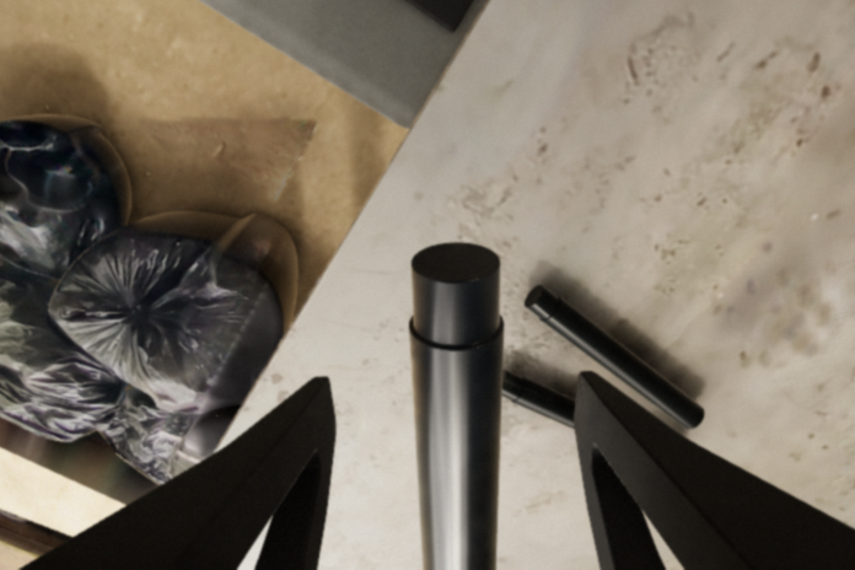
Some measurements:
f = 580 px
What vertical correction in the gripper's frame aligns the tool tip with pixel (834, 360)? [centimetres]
down by 14.0 cm
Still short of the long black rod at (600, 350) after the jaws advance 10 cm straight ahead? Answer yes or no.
yes
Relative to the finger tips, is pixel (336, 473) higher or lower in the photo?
lower
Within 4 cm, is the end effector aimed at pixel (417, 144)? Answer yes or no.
yes
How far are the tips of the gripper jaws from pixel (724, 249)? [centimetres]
about 25.7 cm
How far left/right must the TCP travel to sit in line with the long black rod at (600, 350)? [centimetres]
right by 8.6 cm
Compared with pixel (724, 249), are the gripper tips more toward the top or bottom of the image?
bottom
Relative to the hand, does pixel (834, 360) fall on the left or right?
right
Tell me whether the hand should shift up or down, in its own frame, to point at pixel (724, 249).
down
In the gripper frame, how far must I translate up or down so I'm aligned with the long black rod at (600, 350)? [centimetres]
down by 12.1 cm
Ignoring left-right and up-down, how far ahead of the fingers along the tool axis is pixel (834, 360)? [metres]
about 0.193 m
